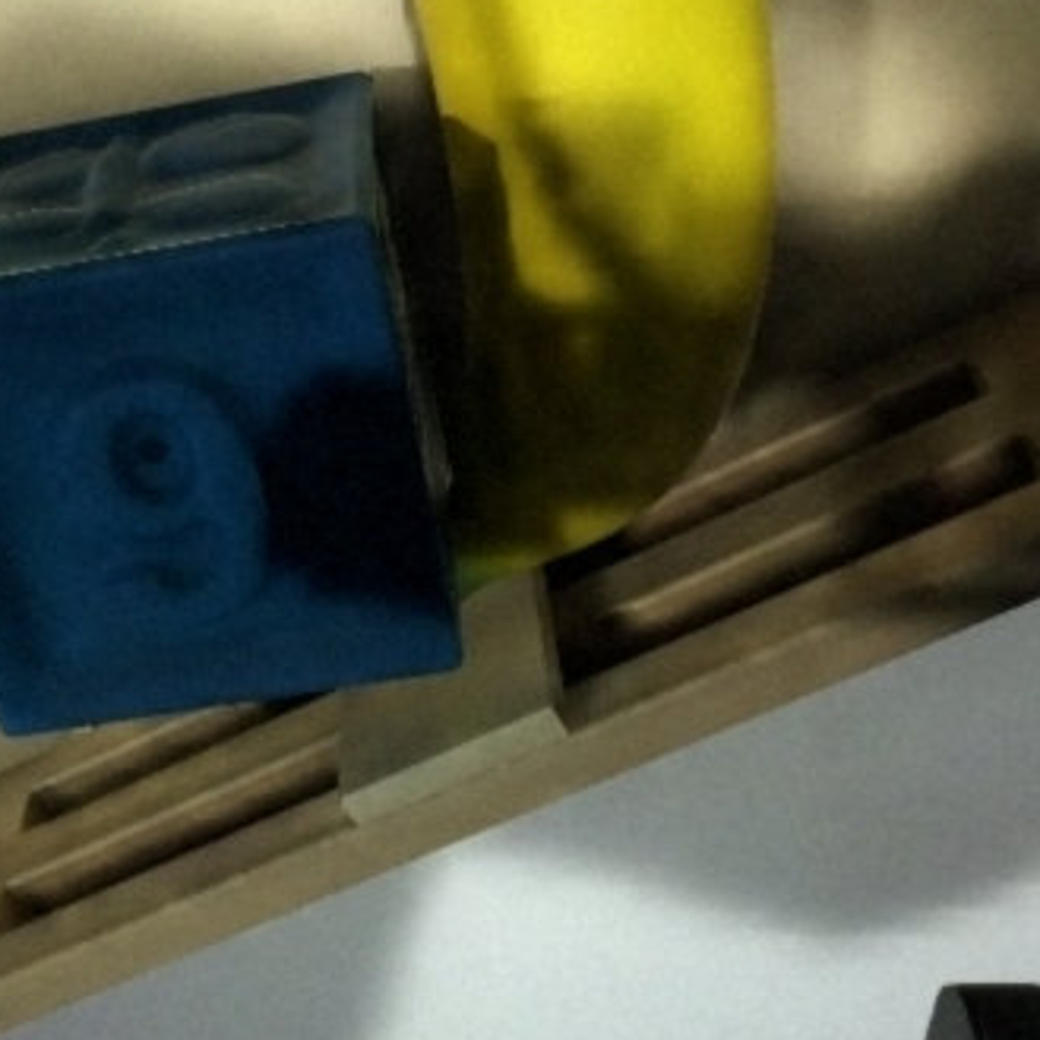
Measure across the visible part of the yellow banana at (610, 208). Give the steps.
True size ~ 3.5 cm
Edges: (458, 226), (774, 190)
Apparent size = sqrt((774 - 458)**2 + (226 - 190)**2) = 318 px
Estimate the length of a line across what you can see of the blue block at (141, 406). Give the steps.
True size ~ 7.4 cm
Edges: (89, 120), (198, 710)
Apparent size = sqrt((198 - 89)**2 + (710 - 120)**2) = 600 px
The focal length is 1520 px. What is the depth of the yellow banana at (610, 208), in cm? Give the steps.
Depth = focal length * true size / apparent size = 1520 * 3.5 / 318 = 16.7 cm
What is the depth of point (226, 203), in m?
0.157
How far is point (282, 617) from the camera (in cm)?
16.9
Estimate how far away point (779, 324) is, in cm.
20.8
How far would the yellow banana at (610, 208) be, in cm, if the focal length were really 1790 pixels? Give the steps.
Depth = focal length * true size / apparent size = 1790 * 3.5 / 318 = 19.7 cm
